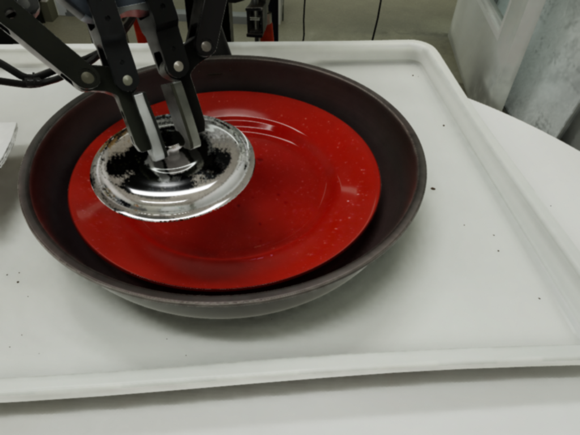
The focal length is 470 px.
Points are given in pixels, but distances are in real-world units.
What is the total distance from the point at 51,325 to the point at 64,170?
140mm

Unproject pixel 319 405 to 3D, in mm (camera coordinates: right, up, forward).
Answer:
(18, -115, 291)

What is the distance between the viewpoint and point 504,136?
50.8 cm

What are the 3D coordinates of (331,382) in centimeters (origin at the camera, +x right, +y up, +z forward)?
(2.6, -10.5, 30.2)

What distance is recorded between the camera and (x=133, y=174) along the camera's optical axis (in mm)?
264

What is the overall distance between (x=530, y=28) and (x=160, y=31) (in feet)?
5.21

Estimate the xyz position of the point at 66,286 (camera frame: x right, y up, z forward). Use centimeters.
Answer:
(-16.2, -5.0, 34.5)

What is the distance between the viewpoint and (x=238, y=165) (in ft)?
0.90

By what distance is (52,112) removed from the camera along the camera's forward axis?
1.665 ft

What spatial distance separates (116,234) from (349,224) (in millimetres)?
175

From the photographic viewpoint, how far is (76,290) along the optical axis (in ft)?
1.12

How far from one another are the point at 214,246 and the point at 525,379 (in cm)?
23.4

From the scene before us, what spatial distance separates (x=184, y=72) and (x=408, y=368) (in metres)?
0.21

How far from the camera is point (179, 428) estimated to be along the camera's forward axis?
0.28 metres

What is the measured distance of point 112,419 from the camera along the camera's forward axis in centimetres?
28.1

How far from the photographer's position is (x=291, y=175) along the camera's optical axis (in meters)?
0.43

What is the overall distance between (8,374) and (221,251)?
0.516 ft

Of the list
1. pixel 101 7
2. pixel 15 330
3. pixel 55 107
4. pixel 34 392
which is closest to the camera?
pixel 101 7

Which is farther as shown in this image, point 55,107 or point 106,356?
point 55,107

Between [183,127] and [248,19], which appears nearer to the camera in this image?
[183,127]

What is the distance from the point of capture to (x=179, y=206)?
254 millimetres

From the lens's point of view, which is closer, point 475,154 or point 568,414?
point 568,414

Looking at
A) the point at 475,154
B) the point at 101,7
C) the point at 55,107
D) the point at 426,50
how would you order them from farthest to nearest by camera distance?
1. the point at 426,50
2. the point at 55,107
3. the point at 475,154
4. the point at 101,7
